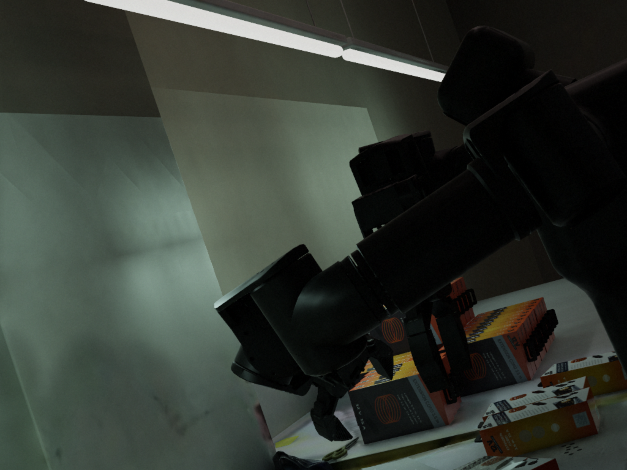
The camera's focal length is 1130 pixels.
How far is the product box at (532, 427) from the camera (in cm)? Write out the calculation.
Physical size ≈ 17.7 cm
Opposite edges: (481, 442), (597, 409)
Size in the image = √((597 − 481)² + (442 − 409)²) = 121 px
Depth = focal length × physical size / size in the image = 1130 × 17.7 / 121 = 165.3 cm
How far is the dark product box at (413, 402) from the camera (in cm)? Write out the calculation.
Physical size ≈ 18.3 cm
Opposite edges: (356, 416), (454, 392)
Size in the image = √((454 − 356)² + (416 − 392)²) = 101 px
Depth = focal length × physical size / size in the image = 1130 × 18.3 / 101 = 204.7 cm
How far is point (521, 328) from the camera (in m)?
2.261
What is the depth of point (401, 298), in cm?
110.3
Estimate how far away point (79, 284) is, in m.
1.608
